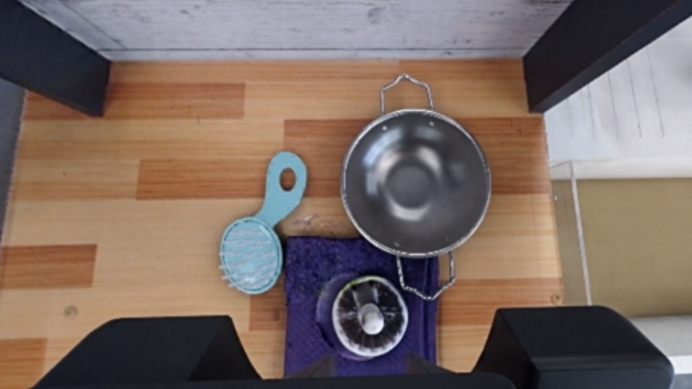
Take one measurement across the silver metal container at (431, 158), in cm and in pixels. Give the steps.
Physical size ≈ 9.9 cm
Edge pixels: (360, 233), (475, 136)
Size in pixels = √((475 - 360)² + (233 - 136)²) = 150 px
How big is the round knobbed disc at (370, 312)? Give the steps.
Physical size ≈ 4.7 cm
Edge pixels: (370, 275), (370, 355)
Size in pixels = 355 - 275 = 80 px
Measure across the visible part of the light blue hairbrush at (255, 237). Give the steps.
Physical size ≈ 9.8 cm
Edge pixels: (240, 290), (282, 151)
Size in pixels = √((282 - 240)² + (290 - 151)²) = 145 px
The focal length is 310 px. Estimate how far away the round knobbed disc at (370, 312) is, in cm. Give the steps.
Depth = focal length × physical size / size in pixels = 310 × 4.7 / 80 = 18.2 cm
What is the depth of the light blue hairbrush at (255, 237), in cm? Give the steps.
Depth = focal length × physical size / size in pixels = 310 × 9.8 / 145 = 21.0 cm
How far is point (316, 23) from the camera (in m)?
0.202
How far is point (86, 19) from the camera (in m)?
0.192
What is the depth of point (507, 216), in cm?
22.9
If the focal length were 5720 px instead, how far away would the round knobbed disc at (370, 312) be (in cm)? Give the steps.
Depth = focal length × physical size / size in pixels = 5720 × 4.7 / 80 = 336.1 cm
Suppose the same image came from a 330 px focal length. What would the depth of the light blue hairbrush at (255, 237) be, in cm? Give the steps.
Depth = focal length × physical size / size in pixels = 330 × 9.8 / 145 = 22.3 cm
